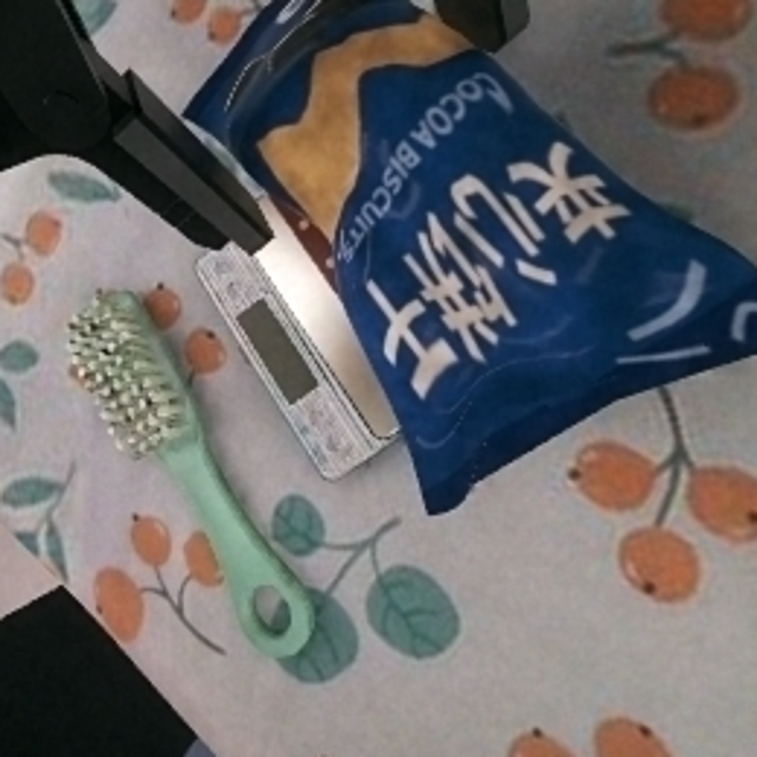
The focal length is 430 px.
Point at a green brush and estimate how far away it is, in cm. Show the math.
Position in the image: (147, 403)
Edges: (90, 305), (289, 654)
Span in the image = sqrt((289 - 90)**2 + (654 - 305)**2) = 402 px
True span ~ 15.5 cm
Depth = focal length * true span / span in the image = 430 * 15.5 / 402 = 16.6 cm
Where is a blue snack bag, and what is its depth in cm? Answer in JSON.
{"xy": [563, 292], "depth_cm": 7.2}
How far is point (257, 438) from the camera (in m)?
0.175
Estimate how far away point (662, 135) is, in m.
0.140
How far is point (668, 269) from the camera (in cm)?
6.9
